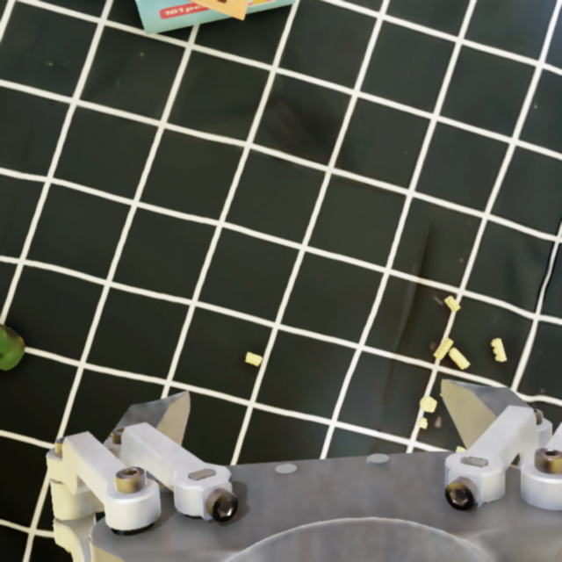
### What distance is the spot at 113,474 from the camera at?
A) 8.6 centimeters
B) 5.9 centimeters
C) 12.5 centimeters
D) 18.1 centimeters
C) 12.5 centimeters

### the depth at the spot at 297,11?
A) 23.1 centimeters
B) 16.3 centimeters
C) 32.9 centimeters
C) 32.9 centimeters

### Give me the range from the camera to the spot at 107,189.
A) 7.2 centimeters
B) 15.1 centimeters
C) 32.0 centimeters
C) 32.0 centimeters

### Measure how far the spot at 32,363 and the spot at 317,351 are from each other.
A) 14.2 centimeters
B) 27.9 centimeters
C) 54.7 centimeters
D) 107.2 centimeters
A) 14.2 centimeters

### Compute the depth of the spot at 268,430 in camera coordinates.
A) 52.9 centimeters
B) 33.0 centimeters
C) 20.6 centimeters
B) 33.0 centimeters

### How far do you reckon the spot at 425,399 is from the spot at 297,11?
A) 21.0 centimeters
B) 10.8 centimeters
A) 21.0 centimeters

